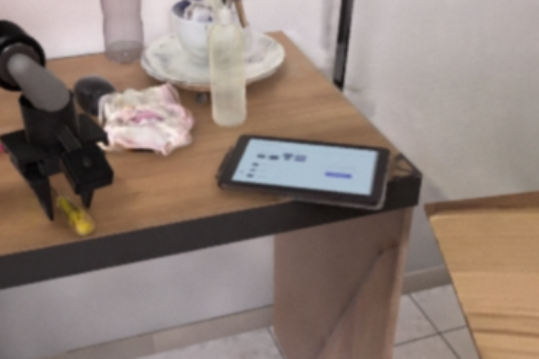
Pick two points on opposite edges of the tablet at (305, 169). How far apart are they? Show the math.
True span ≈ 21.6 cm
Edges: (222, 160), (386, 179)
Span in pixels = √((386 − 222)² + (179 − 160)²) = 165 px
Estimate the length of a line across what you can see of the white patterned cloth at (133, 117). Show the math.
True span ≈ 13.1 cm
Edges: (98, 116), (192, 120)
Span in pixels = √((192 − 98)² + (120 − 116)²) = 94 px
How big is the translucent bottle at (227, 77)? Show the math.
True span ≈ 14.2 cm
Edges: (225, 26), (229, 127)
Span in pixels = √((229 − 225)² + (127 − 26)²) = 101 px
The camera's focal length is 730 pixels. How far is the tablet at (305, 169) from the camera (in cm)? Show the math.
Depth = focal length × true span / span in pixels = 730 × 21.6 / 165 = 95.6 cm
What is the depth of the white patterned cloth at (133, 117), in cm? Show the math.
Depth = focal length × true span / span in pixels = 730 × 13.1 / 94 = 101.7 cm
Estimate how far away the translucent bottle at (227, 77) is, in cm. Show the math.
Depth = focal length × true span / span in pixels = 730 × 14.2 / 101 = 102.6 cm
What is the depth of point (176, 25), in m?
1.180
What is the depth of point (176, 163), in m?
0.975
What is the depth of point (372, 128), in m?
1.059
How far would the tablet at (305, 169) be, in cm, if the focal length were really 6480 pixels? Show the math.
Depth = focal length × true span / span in pixels = 6480 × 21.6 / 165 = 848.3 cm
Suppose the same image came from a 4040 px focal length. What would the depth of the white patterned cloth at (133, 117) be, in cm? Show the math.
Depth = focal length × true span / span in pixels = 4040 × 13.1 / 94 = 563.0 cm
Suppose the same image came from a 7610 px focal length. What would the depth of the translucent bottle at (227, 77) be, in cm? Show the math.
Depth = focal length × true span / span in pixels = 7610 × 14.2 / 101 = 1069.9 cm
